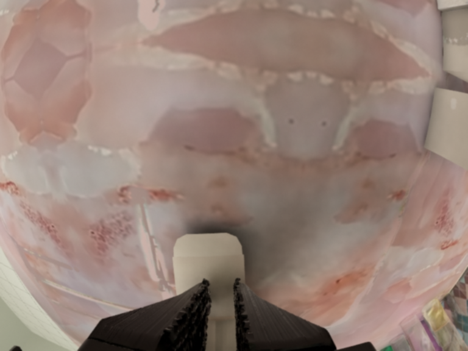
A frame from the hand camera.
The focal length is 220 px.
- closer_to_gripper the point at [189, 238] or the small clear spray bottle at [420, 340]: point at [189, 238]
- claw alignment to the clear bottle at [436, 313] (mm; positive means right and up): 281, -129
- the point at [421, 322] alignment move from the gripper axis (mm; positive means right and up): 312, -183
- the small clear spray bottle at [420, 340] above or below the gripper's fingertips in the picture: below
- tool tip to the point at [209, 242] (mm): 29
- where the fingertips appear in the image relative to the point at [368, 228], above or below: below
